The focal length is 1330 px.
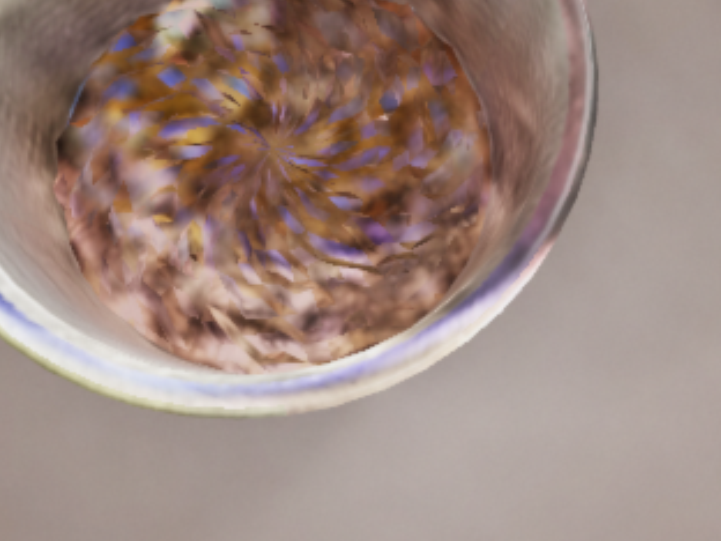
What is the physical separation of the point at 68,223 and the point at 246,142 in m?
0.03

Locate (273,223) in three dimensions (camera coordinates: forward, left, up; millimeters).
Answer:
(180, 11, 6)

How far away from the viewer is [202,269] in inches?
7.12

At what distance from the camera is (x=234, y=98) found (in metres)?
0.19

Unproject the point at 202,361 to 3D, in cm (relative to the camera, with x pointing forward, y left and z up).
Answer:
(18.2, 2.1, -1.2)

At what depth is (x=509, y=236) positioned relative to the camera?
15.1cm

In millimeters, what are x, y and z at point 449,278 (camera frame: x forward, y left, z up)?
(183, -12, -1)

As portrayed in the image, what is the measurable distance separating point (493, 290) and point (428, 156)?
4.2 centimetres

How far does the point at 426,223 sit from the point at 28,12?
58mm

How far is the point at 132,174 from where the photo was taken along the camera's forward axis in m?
0.18

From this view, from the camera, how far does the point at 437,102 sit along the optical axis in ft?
0.62

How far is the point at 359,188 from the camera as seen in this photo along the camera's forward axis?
182 mm

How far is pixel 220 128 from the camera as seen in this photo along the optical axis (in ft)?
0.61

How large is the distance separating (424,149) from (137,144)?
3.9 cm

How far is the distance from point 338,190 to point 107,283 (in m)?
0.03

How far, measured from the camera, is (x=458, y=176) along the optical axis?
0.615 ft

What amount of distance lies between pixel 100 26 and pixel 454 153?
5.2 cm

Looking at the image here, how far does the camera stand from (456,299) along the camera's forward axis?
0.15m
